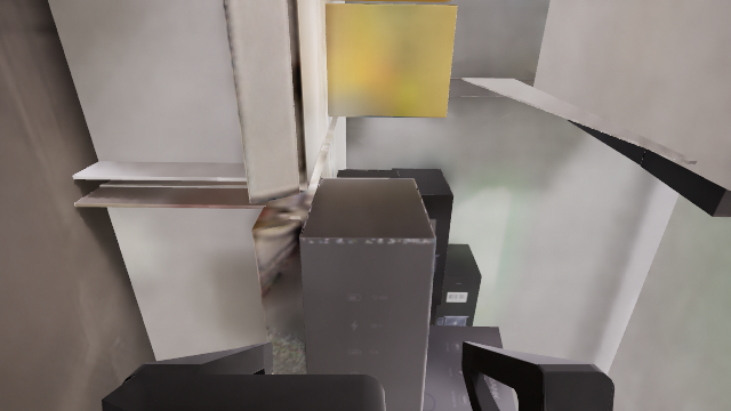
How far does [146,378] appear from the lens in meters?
0.105

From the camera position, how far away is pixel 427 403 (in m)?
0.385

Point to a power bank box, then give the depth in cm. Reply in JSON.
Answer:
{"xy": [351, 239], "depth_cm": 20.2}

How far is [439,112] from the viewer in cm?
35.5

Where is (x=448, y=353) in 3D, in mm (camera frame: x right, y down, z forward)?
(88, 157, 418)

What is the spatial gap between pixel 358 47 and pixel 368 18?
23 mm

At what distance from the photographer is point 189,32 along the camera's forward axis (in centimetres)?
23.5

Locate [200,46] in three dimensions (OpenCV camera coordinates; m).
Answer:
(-0.100, -0.096, 0.238)

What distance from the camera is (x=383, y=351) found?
0.754ft

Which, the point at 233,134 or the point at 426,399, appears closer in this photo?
the point at 233,134

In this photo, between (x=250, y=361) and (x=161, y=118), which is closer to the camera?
(x=250, y=361)

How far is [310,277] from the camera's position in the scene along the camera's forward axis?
0.211m

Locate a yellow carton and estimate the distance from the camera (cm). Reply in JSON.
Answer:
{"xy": [386, 41], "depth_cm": 33.0}

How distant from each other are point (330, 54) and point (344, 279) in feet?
0.687

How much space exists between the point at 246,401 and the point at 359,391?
0.029 m

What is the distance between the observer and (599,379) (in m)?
0.108

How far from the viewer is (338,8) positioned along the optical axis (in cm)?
32.0

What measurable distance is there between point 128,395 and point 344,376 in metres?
0.055

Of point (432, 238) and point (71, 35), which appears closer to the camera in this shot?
point (432, 238)
